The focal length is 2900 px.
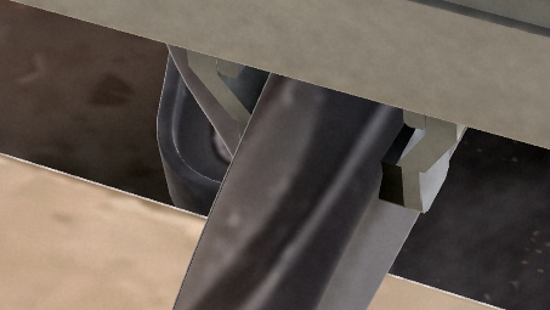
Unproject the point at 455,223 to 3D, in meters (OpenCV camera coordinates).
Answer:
(0.065, 0.024, 1.039)

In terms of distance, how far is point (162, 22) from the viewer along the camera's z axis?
688 mm

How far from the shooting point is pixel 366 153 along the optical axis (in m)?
0.703

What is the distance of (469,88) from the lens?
65.8 cm

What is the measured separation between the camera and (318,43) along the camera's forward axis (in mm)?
669

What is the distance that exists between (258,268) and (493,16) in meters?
0.090

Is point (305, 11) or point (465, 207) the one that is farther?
point (465, 207)

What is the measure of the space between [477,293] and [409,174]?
31.7cm

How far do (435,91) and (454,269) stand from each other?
0.366 metres

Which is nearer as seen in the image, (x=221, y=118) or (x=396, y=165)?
(x=396, y=165)

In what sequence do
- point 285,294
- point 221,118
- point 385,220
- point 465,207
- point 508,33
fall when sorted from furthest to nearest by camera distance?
point 465,207 → point 221,118 → point 385,220 → point 285,294 → point 508,33

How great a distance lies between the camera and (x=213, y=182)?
1.040 meters

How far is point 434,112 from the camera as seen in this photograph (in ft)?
2.199

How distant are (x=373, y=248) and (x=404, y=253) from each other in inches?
11.32

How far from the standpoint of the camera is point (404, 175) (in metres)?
0.706

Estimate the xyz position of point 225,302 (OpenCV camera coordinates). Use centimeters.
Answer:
(-1.2, 3.5, 68.6)

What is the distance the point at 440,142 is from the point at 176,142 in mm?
388

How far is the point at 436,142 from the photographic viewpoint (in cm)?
69.0

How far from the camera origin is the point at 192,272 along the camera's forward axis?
0.686 metres

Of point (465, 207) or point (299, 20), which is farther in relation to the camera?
point (465, 207)

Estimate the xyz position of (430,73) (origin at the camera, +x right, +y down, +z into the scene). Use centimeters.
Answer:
(3.5, -1.9, 66.0)

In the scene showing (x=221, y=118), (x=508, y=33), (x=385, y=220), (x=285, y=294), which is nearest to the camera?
(x=508, y=33)
